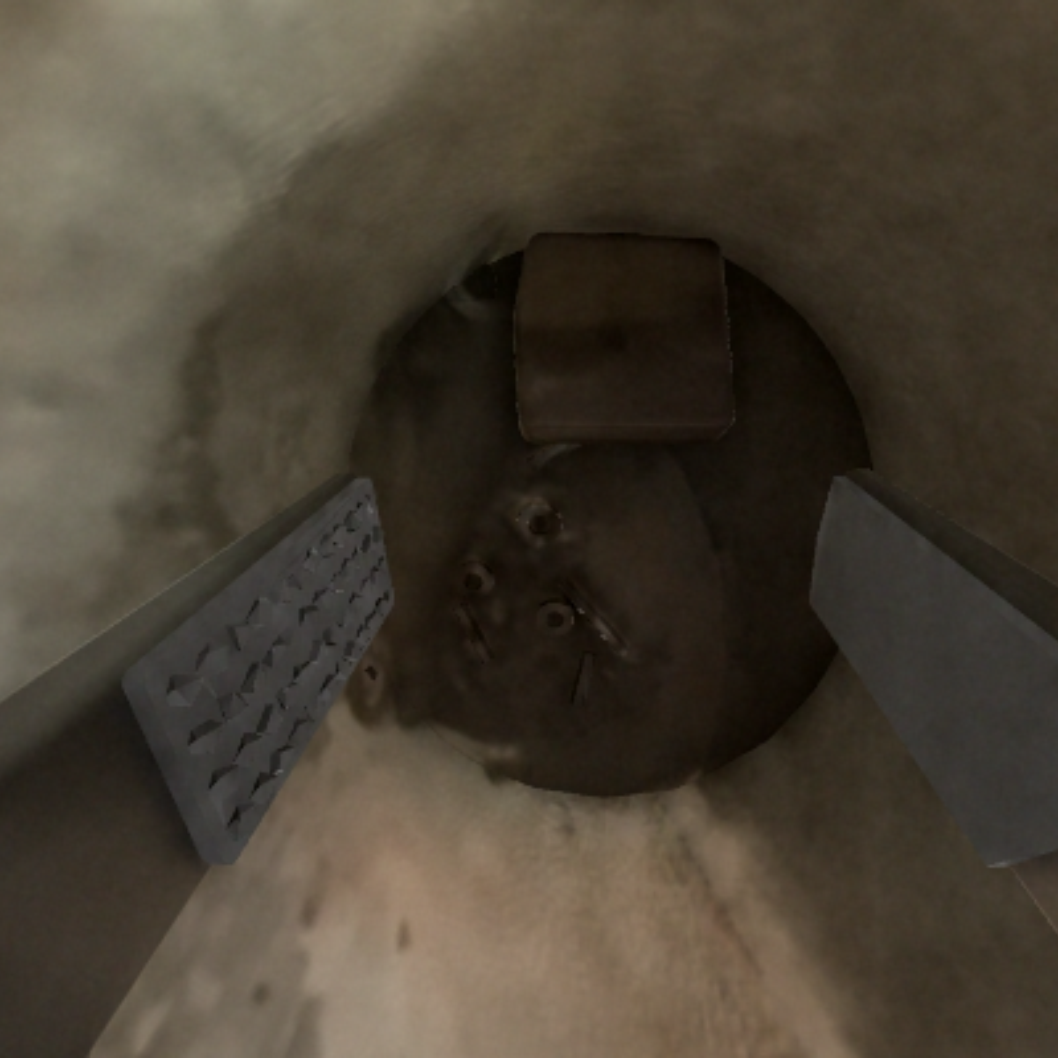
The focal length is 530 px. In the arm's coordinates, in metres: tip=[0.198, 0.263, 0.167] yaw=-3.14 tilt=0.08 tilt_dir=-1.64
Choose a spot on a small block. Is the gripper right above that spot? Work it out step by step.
Small block: pixel (588, 368)
Spot straight below the gripper: (595, 445)
Gap right in the image: about -0.002 m
Gap up in the image: about 0.024 m
Image right, in the arm's axes = (cos(yaw), sin(yaw)) = (cos(-3.14), sin(-3.14)) = (-1.000, -0.002)
Image up, in the arm's axes = (-sin(yaw), cos(yaw)) = (0.002, -1.000)
Move = gap right * image right + gap up * image up = -0.002 * (-1.000, -0.002) + 0.024 * (0.002, -1.000) = (0.002, -0.024) m
New position = tip + move = (0.198, 0.263) + (0.002, -0.024) = (0.200, 0.239) m
Length of the move = sqrt(0.002^2 + (-0.024)^2) = 0.024 m
Lined up (within 0.02 m)? 0.024 >= 0.02, so no
